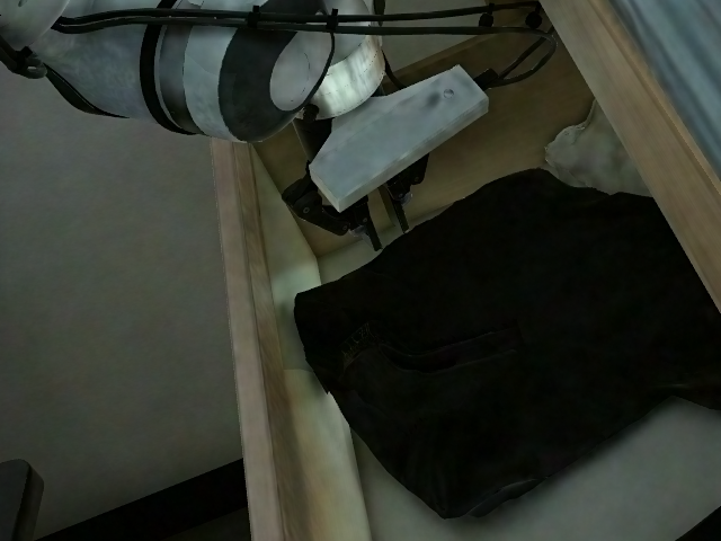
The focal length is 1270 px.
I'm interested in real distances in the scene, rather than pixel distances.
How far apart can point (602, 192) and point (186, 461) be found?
2.615ft

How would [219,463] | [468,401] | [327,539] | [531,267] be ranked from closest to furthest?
1. [327,539]
2. [468,401]
3. [531,267]
4. [219,463]

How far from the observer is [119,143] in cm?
131.2

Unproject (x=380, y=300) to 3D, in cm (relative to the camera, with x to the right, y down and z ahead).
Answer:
(1.5, 2.2, 95.1)

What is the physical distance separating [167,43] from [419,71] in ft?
0.954

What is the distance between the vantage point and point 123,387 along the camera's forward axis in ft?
4.986

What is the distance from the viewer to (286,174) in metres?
1.063

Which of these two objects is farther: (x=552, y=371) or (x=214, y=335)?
(x=214, y=335)

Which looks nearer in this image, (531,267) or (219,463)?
(531,267)

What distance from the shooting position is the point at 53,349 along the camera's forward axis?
1.466 m

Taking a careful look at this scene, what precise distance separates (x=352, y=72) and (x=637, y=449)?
1.056ft

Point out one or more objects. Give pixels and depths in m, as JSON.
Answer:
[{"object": "black clothing", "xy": [442, 321], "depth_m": 0.938}]

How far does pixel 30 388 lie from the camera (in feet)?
4.909

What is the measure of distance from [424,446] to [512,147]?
12.44 inches

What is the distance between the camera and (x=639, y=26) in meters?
0.471

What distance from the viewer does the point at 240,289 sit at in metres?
0.838

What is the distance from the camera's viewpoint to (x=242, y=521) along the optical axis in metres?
1.661

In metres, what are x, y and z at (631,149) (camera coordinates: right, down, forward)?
(0.132, -0.059, 0.618)
